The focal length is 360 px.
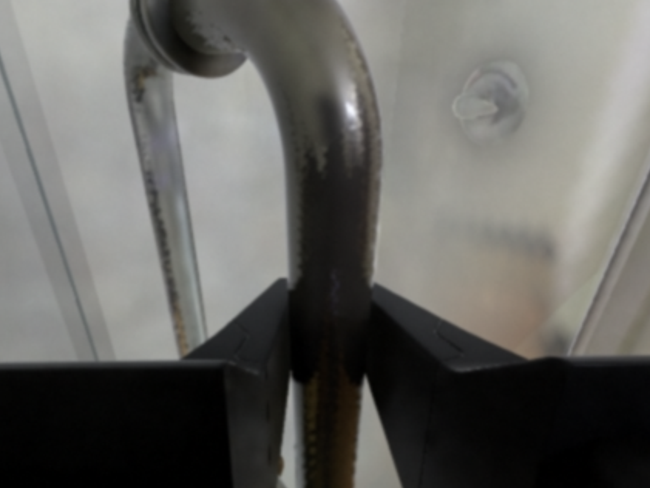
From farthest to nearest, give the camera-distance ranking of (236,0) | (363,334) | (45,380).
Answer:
(363,334) → (236,0) → (45,380)

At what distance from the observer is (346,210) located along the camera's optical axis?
0.064 metres

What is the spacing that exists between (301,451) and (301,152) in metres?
0.083

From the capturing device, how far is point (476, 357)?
0.203ft

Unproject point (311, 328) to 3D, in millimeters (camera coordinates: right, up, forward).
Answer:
(-4, -18, 77)

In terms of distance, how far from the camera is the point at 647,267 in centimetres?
62.1

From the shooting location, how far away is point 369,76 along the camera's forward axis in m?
0.060

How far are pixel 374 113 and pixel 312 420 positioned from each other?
7.4 centimetres

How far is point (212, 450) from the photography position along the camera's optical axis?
0.120 ft

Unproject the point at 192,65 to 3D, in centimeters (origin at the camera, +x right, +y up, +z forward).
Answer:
(-3.5, 4.7, 8.9)

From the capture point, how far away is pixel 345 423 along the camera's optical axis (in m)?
0.092

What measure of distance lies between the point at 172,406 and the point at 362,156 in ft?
0.149

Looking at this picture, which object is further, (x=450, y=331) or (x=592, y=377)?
(x=450, y=331)

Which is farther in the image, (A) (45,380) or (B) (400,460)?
(B) (400,460)

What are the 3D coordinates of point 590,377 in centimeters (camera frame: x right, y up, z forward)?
(2.5, -1.2, 3.8)

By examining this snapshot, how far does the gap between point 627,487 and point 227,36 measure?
0.278ft

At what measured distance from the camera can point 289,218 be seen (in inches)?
2.72

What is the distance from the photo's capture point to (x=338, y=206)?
0.207 ft

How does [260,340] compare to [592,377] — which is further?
[260,340]

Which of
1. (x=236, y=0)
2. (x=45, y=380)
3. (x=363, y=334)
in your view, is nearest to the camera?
(x=45, y=380)

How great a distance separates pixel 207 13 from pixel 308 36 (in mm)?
29

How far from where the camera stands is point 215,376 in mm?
33

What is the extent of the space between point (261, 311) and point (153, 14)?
7.4cm
